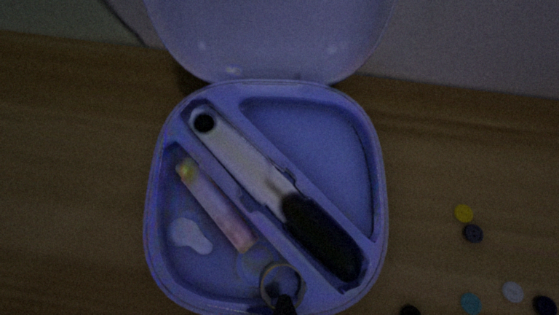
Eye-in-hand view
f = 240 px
The blue button at <473, 308> and the white button at <510, 290> are 2.7 cm apart.
Of the surface at <232, 289> and the blue button at <473, 308>, the one nearer the lens is the surface at <232, 289>.
Ranking the white button at <510, 290> and the short hollow cylinder at <300, 296> by depth, the farther comes out as the white button.
The distance between the lens and the navy button at <541, 305> is 13.9 cm.
The greyish purple button at <476, 235> is at a depth of 14.9 cm.
